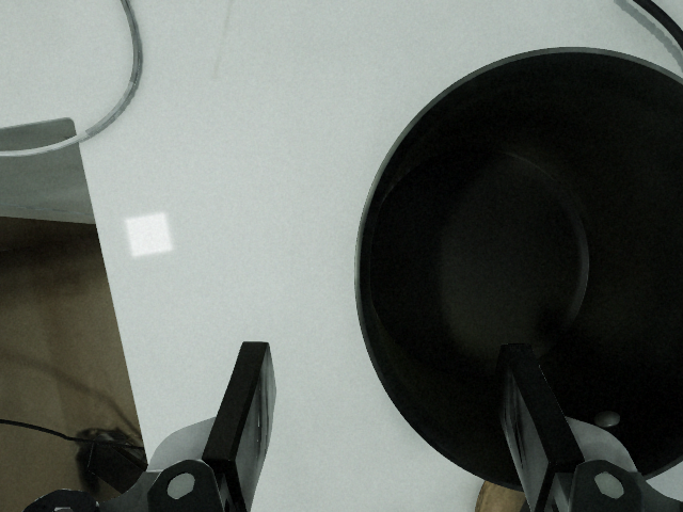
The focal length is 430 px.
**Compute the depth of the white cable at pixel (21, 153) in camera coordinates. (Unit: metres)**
Maybe 0.258 metres.

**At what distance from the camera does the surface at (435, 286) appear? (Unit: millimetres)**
That's 265 millimetres.

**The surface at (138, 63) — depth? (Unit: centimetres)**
Roughly 25.9 centimetres.

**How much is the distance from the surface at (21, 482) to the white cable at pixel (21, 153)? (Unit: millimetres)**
That's roughly 1292 millimetres.

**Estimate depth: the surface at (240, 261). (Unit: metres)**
0.266 metres from the camera.

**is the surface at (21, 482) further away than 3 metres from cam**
No.

